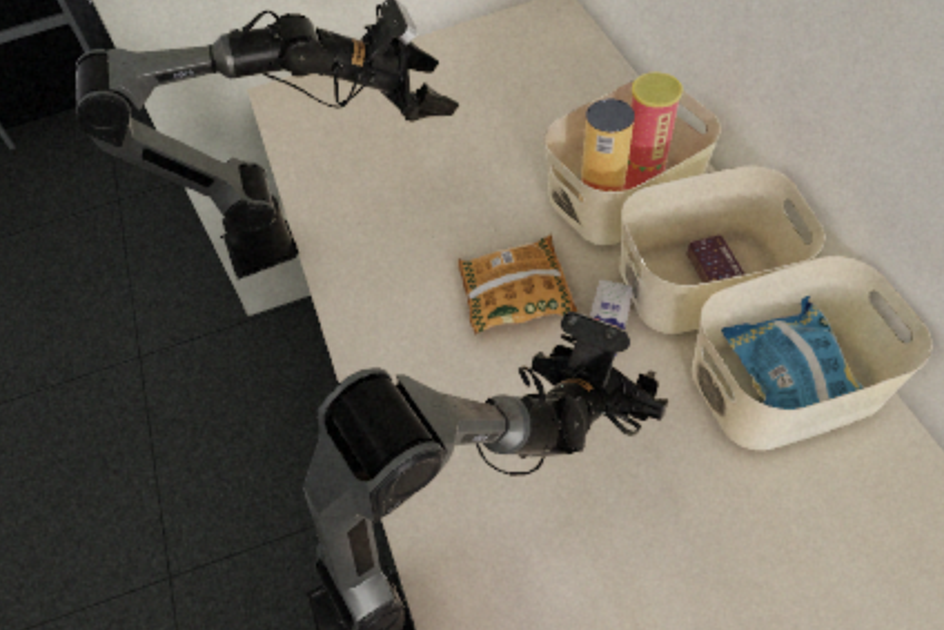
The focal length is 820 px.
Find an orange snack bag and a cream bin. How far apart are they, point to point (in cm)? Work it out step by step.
Orange snack bag: pixel (522, 283), depth ≈ 122.0 cm
Cream bin: pixel (898, 359), depth ≈ 103.5 cm
Difference across the image ≈ 45.2 cm
Depth difference = 122.0 - 103.5 = 18.5 cm
Total distance = sqrt(difference across the image^2 + depth difference^2) = sqrt(45.2^2 + 18.5^2) = 48.8 cm
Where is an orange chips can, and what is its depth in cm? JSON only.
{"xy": [606, 150], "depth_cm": 118.5}
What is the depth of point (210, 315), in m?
2.24
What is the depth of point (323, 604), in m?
0.90
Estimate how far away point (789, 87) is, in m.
1.09
